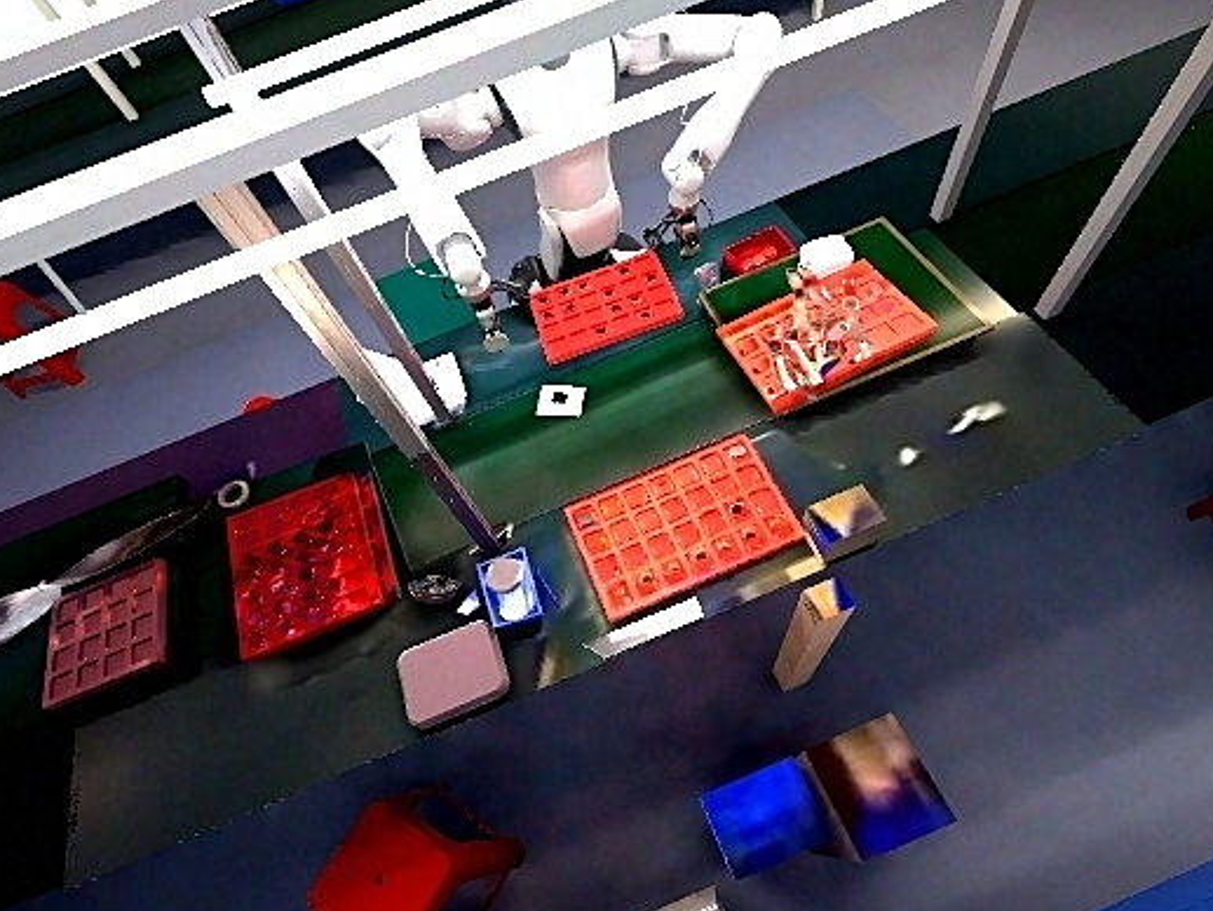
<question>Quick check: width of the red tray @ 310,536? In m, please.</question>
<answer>0.34</answer>
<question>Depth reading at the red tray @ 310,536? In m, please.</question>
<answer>1.49</answer>
